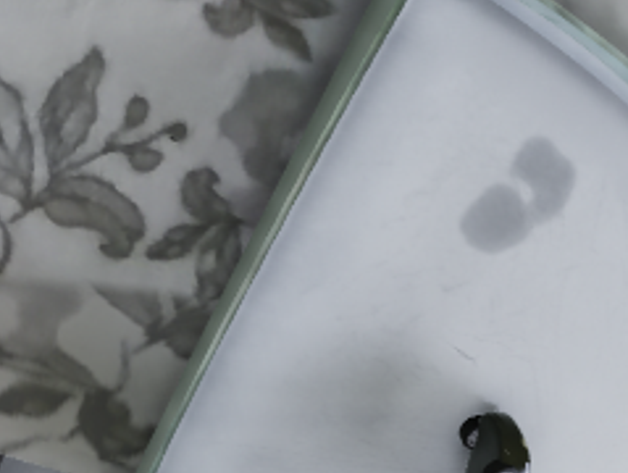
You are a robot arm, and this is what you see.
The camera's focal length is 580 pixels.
Along the camera's viewing axis, pixel (413, 185) is 17.8 cm out.
The 3D distance between pixel (316, 216) and the black toy car at (505, 445) comes to 10.6 cm.
The depth at the black toy car at (505, 445) is 19.2 cm.
The camera sees pixel (618, 130) at a depth of 17.7 cm.
The actual distance between pixel (579, 279) and pixel (424, 158) is close to 7.7 cm.
The distance from the camera to pixel (222, 408) exceeds that to pixel (424, 158) by 3.0 cm.
The segment joining pixel (222, 408) and pixel (534, 416) has a length of 12.8 cm.
Between pixel (413, 185) and pixel (618, 130), the distance is 7.5 cm.
